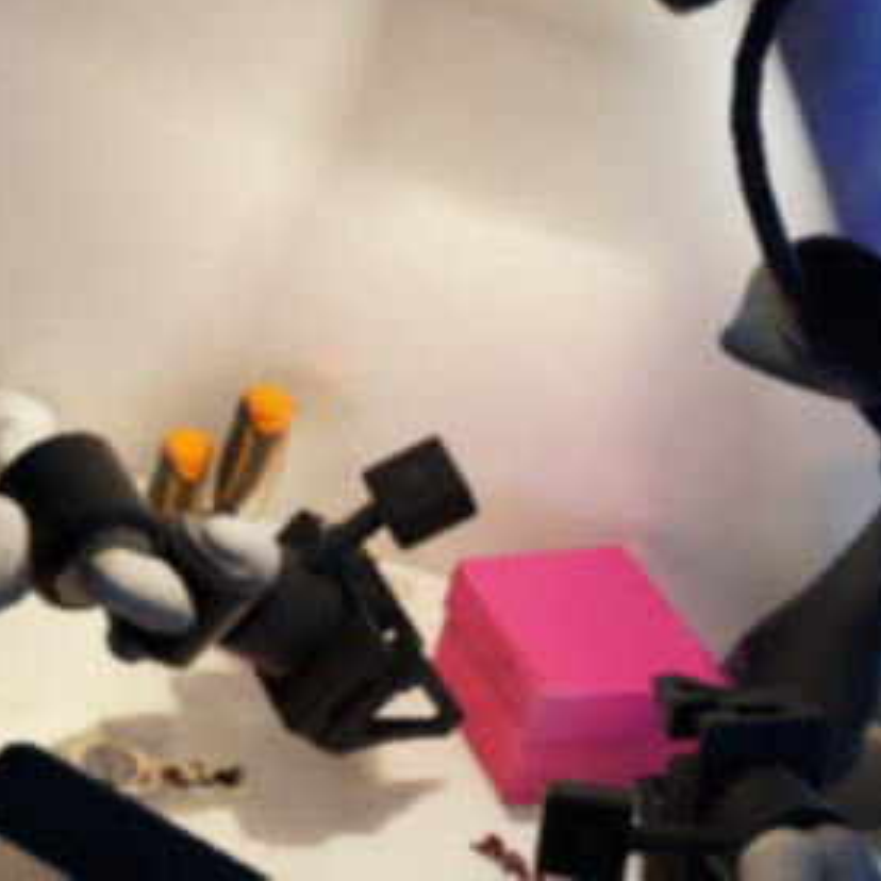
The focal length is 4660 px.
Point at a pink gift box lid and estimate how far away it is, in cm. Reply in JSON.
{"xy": [521, 630], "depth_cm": 226.6}
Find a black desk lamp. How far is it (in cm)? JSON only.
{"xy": [831, 646], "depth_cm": 227.0}
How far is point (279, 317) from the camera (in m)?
2.338
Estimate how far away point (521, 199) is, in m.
2.274
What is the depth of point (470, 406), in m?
2.345
